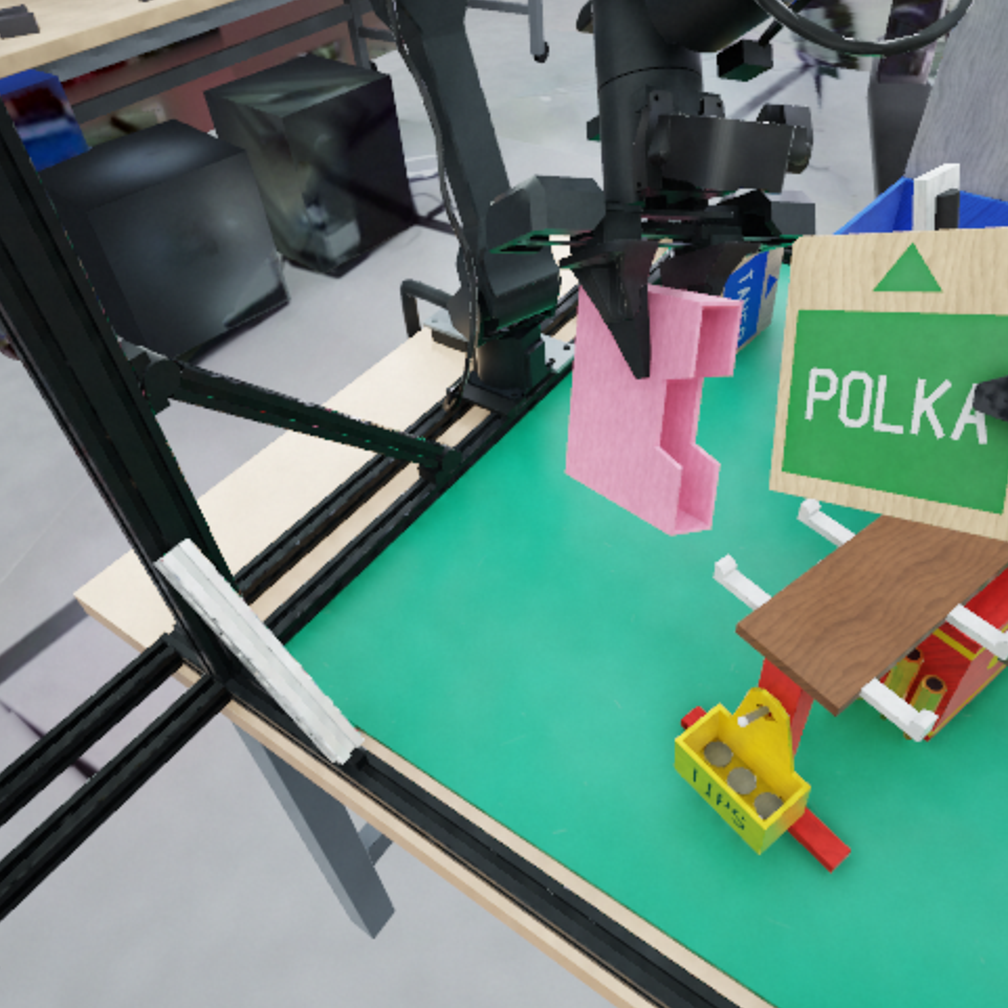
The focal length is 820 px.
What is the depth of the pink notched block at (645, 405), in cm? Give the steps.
Physical span: about 12.9 cm
Endpoints: (630, 512), (662, 287)
Span in pixels = sqrt((662 - 630)^2 + (512 - 287)^2) = 227 px
Depth = focal length * physical span / span in pixels = 820 * 12.9 / 227 = 46.6 cm
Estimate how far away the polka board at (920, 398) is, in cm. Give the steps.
Physical span: about 11.8 cm
Endpoints: (908, 519), (937, 230)
Span in pixels = sqrt((937 - 908)^2 + (519 - 230)^2) = 290 px
Depth = focal length * physical span / span in pixels = 820 * 11.8 / 290 = 33.4 cm
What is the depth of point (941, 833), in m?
0.478
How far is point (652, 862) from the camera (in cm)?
47.7
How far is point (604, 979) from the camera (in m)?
0.441
